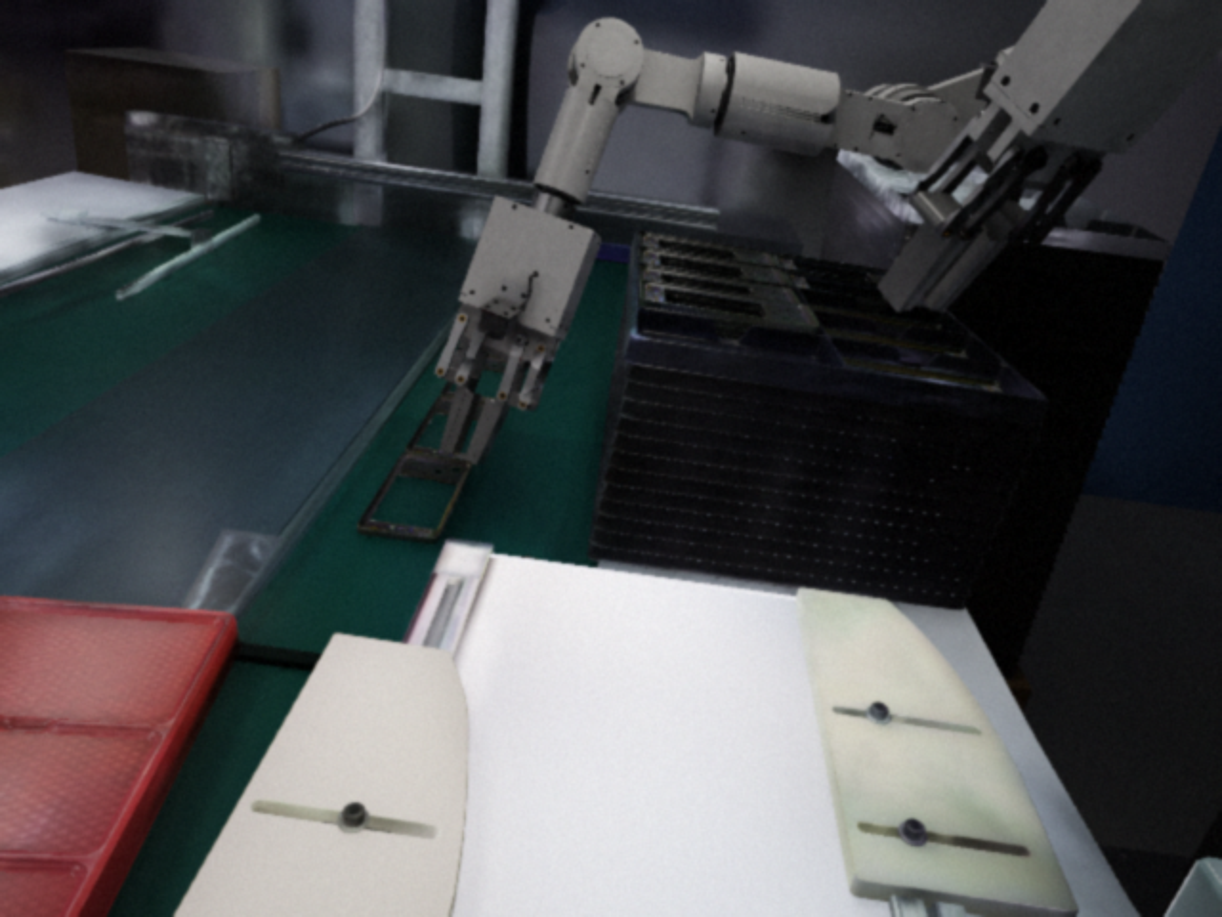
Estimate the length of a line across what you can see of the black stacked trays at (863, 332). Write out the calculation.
Actual size ~ 36.9 cm
Opposite edges: (626, 295), (996, 354)
Size in the image = sqrt((996 - 626)**2 + (354 - 295)**2) = 375 px
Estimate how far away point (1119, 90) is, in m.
0.441
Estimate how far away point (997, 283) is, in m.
1.222
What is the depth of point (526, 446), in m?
1.076
